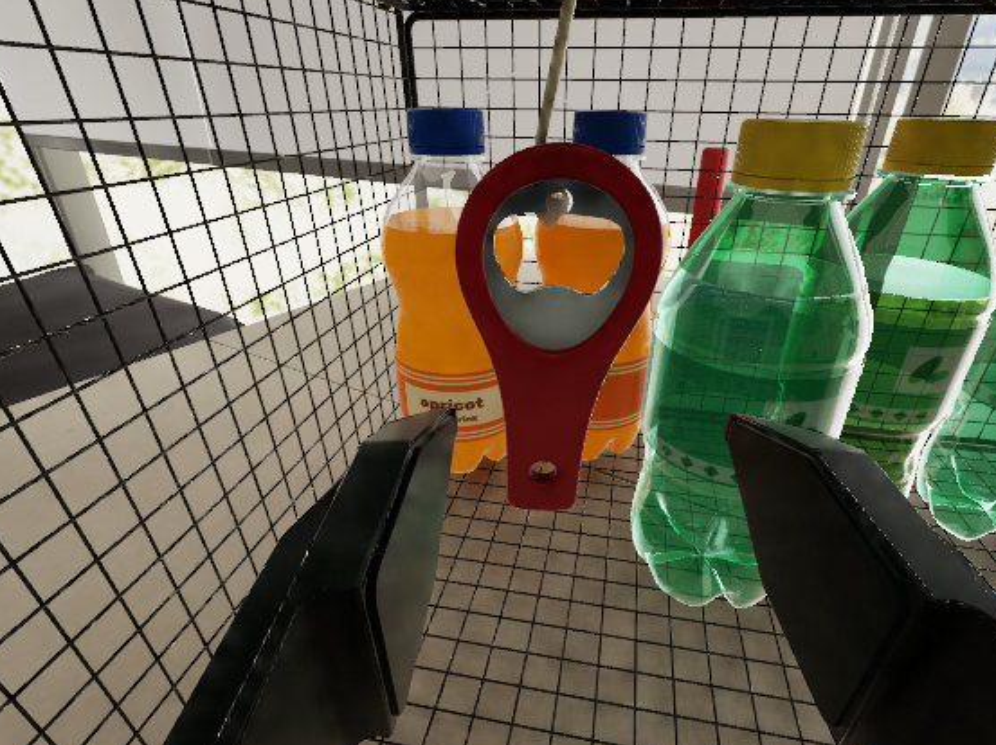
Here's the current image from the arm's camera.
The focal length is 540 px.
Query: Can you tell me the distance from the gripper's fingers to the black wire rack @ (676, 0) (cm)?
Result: I estimate 22 cm.
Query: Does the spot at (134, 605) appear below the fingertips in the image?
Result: Yep.
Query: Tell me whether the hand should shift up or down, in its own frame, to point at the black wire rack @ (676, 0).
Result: The gripper should go up.
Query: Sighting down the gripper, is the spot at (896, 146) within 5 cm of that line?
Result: Nope
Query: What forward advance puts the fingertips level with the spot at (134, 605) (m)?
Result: Estimated 0.05 m.
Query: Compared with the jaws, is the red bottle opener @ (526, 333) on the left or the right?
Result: Hmm, left.
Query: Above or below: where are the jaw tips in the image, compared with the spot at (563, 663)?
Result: The jaw tips appear above the spot at (563, 663) in the image.
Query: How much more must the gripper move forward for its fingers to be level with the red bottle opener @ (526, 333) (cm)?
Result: 3 cm forward.
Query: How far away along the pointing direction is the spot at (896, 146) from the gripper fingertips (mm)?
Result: Roughly 113 mm.
